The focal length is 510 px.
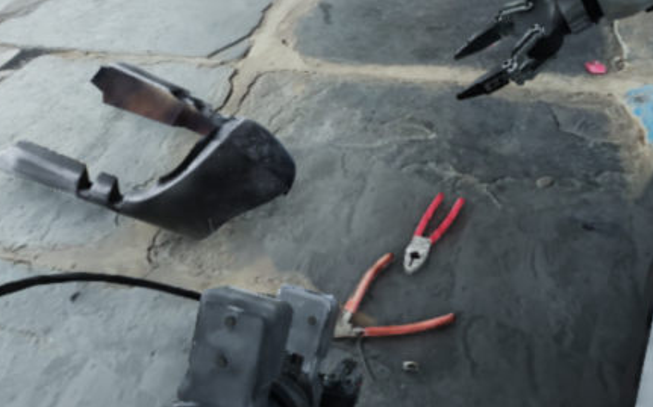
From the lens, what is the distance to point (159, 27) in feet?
4.533

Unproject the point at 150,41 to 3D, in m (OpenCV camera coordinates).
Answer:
(-0.454, -0.413, 1.327)

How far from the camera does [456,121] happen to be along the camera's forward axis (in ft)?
3.274

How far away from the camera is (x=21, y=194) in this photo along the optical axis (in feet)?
2.990

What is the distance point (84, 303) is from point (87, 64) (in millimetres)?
764

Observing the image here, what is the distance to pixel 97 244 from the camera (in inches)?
31.87

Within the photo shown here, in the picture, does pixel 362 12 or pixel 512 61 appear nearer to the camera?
pixel 512 61

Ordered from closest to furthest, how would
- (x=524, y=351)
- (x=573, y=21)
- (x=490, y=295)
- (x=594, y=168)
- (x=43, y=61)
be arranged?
(x=573, y=21) < (x=524, y=351) < (x=490, y=295) < (x=594, y=168) < (x=43, y=61)

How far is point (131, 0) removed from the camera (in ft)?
5.018

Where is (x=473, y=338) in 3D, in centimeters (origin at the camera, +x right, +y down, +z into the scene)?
(18.5, 17.3, 65.8)

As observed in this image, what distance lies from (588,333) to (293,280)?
1.271 ft

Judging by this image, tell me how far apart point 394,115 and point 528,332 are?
50.8cm

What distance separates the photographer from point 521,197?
0.841 m

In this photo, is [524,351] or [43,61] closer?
[524,351]

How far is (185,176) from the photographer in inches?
28.68

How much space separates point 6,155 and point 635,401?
3.114 feet

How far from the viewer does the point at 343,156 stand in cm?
94.1
